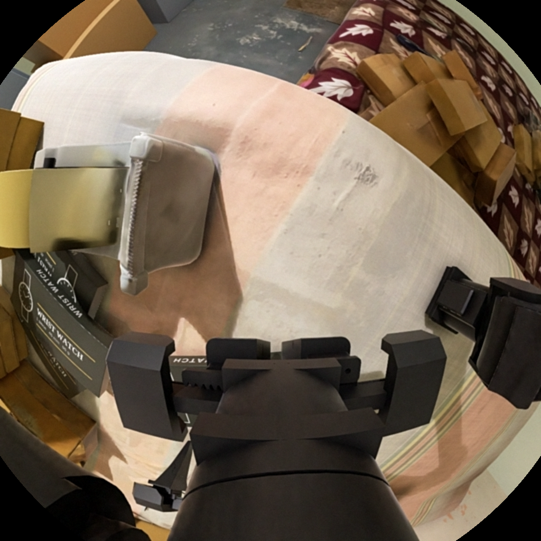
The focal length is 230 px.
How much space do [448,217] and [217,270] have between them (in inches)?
10.16

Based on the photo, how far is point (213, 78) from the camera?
14.9 cm

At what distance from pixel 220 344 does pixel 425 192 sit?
0.795 ft

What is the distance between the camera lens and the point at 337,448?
39 millimetres

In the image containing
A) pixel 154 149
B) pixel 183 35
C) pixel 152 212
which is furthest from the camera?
pixel 183 35

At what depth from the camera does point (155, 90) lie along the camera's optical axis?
144 millimetres

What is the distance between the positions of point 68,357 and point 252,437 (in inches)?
11.14

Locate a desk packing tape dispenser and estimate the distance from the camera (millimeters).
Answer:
[177,188], 125 millimeters

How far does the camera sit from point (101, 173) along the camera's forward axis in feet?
0.346

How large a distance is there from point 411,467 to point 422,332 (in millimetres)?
481

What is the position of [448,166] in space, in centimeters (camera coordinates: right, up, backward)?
(40.3, 23.5, -36.1)

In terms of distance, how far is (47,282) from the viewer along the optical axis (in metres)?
0.170

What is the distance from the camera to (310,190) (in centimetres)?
17.8

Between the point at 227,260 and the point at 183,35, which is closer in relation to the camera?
the point at 227,260

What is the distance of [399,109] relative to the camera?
0.300 m

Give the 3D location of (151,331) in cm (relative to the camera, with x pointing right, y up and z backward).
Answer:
(-13.5, -6.9, -22.7)

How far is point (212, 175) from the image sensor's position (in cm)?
16.5

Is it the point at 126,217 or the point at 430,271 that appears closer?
the point at 126,217
